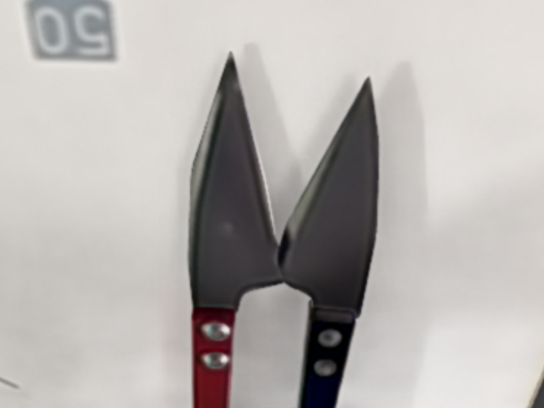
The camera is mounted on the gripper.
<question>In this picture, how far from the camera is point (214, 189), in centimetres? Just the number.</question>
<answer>11.3</answer>
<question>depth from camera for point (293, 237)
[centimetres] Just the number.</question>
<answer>11.7</answer>
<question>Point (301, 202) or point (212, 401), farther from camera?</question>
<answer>point (212, 401)</answer>
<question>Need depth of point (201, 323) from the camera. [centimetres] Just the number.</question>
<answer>12.5</answer>
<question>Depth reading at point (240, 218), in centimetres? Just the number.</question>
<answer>11.6</answer>
